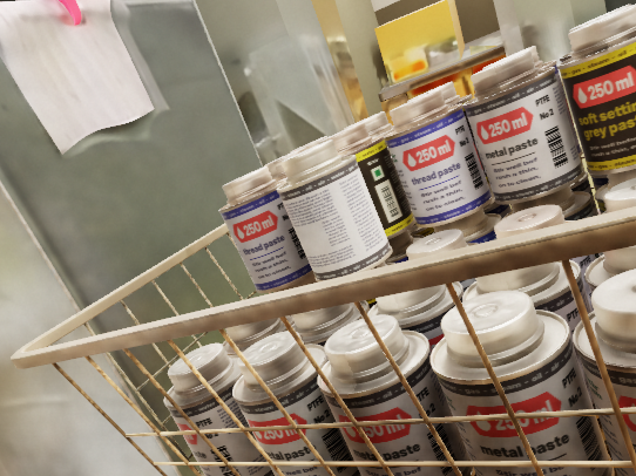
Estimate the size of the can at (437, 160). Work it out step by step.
True span ≈ 9.9 cm
Opposite edges: (414, 99), (459, 219)
Apparent span = sqrt((459 - 414)^2 + (219 - 99)^2) = 128 px
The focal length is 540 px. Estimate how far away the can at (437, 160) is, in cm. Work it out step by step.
Distance from the camera = focal length * true span / apparent span = 540 * 9.9 / 128 = 41.8 cm
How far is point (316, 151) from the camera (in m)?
0.389
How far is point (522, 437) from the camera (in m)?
0.208
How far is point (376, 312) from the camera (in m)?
0.369
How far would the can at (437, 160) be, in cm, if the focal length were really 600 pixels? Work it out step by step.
Distance from the camera = focal length * true span / apparent span = 600 * 9.9 / 128 = 46.4 cm
